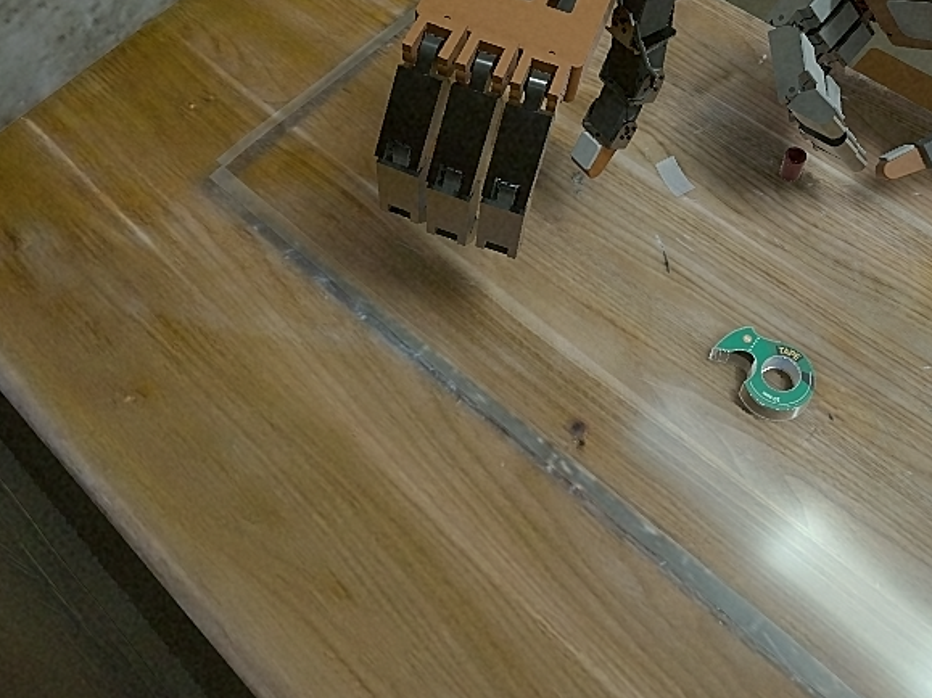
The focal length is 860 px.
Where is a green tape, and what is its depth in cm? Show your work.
Pixel: (802, 367)
Edge pixels: (729, 334), (804, 409)
Size in the image = sqrt((804 - 729)^2 + (409 - 334)^2) = 106 px
True size: about 7.9 cm
Depth = focal length * true size / size in the image = 860 * 7.9 / 106 = 64.1 cm
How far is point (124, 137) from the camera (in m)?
0.861
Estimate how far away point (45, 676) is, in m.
0.489
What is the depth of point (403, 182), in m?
0.595
